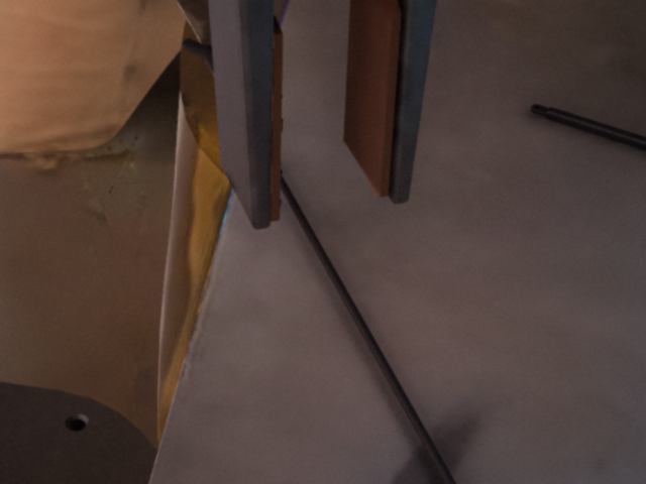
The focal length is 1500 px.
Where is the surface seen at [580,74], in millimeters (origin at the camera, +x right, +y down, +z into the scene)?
(73, -47, 423)

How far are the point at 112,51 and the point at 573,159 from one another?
114.5 cm

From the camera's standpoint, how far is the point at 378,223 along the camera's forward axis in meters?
0.363

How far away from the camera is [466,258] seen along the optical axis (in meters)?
0.354

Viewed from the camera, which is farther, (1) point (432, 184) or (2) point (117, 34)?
(2) point (117, 34)

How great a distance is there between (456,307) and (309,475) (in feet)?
0.205

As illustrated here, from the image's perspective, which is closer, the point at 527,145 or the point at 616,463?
the point at 616,463

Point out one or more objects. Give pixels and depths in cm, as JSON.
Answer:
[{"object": "thin dark rod", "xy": [627, 140], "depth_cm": 39.2}, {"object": "long thin black rod", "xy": [414, 415], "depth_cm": 30.6}]

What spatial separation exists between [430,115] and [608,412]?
4.61 inches

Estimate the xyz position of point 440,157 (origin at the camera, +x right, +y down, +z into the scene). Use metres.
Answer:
(0.030, -0.022, 0.387)

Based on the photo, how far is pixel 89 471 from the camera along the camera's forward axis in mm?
770

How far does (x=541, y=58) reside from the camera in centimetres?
42.8

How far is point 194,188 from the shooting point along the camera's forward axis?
0.785 meters

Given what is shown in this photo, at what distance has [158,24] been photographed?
144.0 centimetres

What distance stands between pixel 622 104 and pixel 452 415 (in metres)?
0.135

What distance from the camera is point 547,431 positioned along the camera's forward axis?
1.013ft

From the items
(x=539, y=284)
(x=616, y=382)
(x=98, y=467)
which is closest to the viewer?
(x=616, y=382)

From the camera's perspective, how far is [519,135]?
0.396 meters
